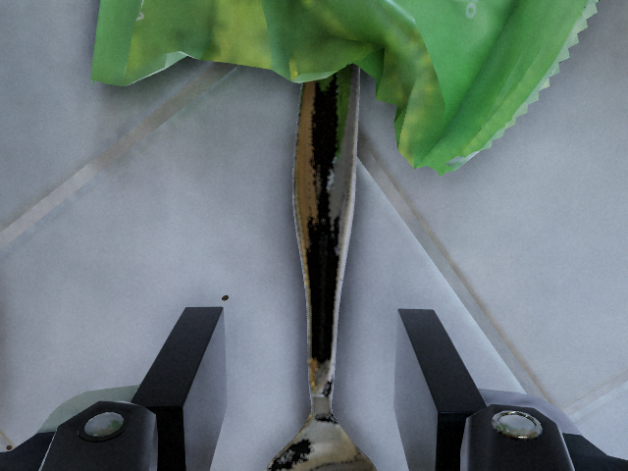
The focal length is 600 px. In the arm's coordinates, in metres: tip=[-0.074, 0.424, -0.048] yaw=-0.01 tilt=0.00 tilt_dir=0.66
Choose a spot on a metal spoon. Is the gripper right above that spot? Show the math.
Metal spoon: pixel (330, 235)
Spot straight below the gripper: (312, 327)
Error right in the image: about 0.004 m
Error up in the image: about 0.020 m
Image right, in the arm's axes = (cos(yaw), sin(yaw)) = (cos(-0.01), sin(-0.01)) = (1.000, -0.010)
Image up, in the arm's axes = (-sin(yaw), cos(yaw)) = (0.010, 1.000)
Move = error right * image right + error up * image up = 0.004 * (1.000, -0.010) + 0.020 * (0.010, 1.000) = (0.004, 0.020) m
Goal = tip + move = (-0.074, 0.424) + (0.004, 0.020) = (-0.070, 0.444) m
Length of the move = sqrt(0.004^2 + 0.020^2) = 0.02040 m
Lined up (within 0.02 m)? 0.02040 >= 0.02, so no
